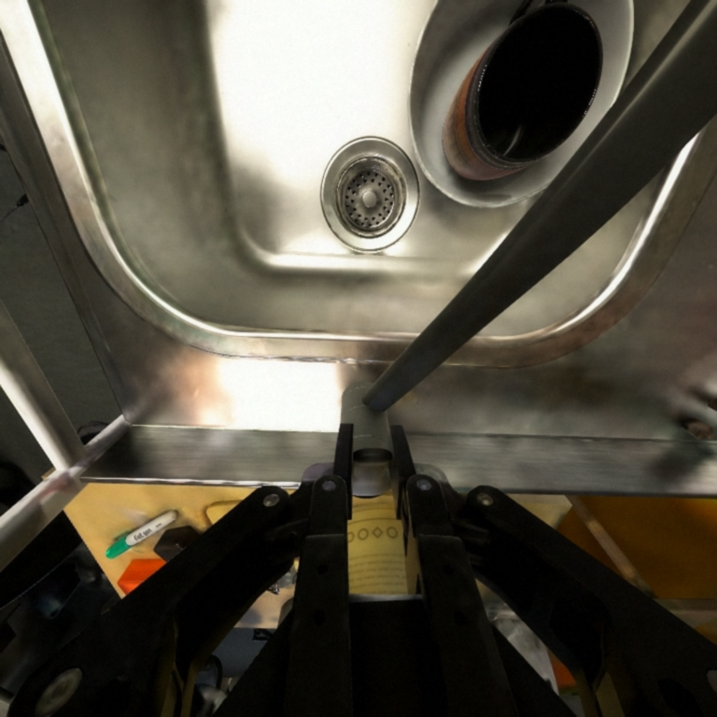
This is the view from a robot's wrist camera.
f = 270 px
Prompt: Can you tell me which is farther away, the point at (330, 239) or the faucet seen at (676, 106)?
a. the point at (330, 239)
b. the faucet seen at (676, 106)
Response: a.

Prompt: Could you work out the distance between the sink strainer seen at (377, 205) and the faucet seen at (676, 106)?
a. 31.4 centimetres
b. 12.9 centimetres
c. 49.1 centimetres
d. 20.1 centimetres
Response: a.

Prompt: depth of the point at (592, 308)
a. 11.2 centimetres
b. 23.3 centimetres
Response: b.

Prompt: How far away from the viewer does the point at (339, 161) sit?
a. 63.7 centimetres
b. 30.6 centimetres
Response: b.

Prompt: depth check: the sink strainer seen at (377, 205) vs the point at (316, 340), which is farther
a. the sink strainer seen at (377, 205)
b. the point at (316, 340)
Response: a.

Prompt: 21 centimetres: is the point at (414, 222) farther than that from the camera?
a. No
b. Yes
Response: b.

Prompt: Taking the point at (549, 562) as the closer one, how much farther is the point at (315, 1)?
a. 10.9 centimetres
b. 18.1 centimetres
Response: b.

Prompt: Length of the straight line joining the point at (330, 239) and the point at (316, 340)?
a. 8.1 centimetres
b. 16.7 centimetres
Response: b.

